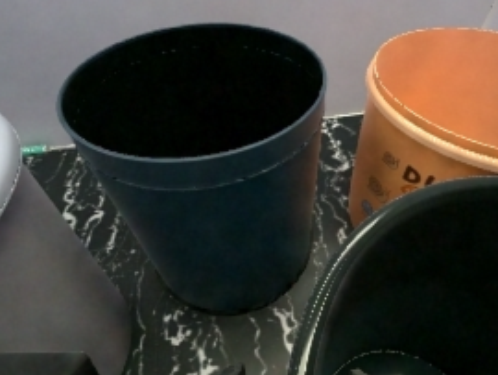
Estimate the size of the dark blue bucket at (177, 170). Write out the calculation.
Real size ≈ 33.3 cm
Opposite edges: (152, 31), (304, 271)
Apparent size = √((304 − 152)² + (271 − 31)²) = 284 px
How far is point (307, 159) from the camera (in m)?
0.25
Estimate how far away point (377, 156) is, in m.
0.32
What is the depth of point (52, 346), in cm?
21.8
